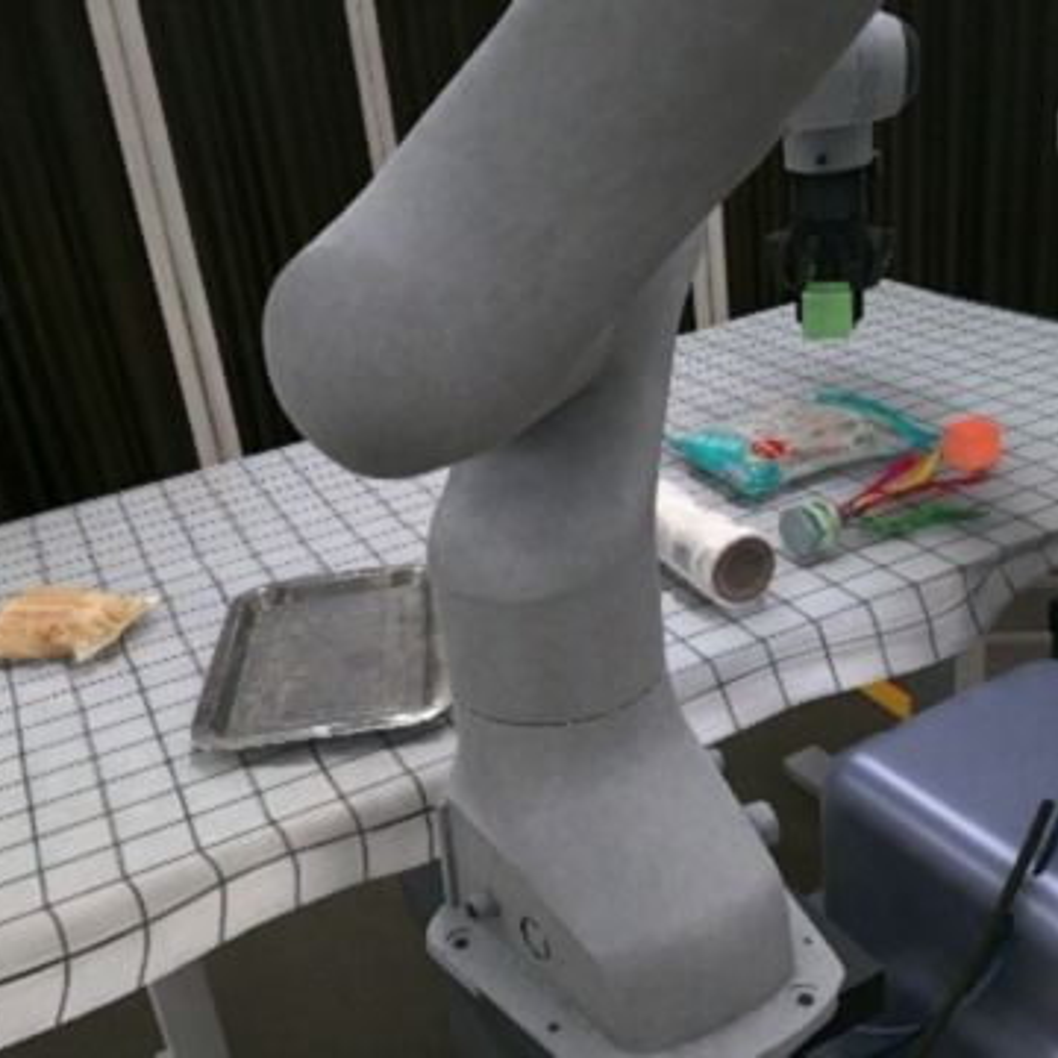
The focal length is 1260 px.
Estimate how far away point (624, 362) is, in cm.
55.7
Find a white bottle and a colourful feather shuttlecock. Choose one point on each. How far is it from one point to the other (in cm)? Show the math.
White bottle: pixel (742, 571), depth ≈ 96.8 cm
Colourful feather shuttlecock: pixel (800, 524), depth ≈ 102.5 cm
Difference in the image plane ≈ 6.9 cm
Depth difference = 102.5 - 96.8 = 5.7 cm
Total distance = √(difference in the image plane² + depth difference²) = √(6.9² + 5.7²) = 8.9 cm
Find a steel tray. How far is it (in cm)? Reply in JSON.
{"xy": [277, 630], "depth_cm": 104.2}
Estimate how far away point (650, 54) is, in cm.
41.7
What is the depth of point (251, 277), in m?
1.808
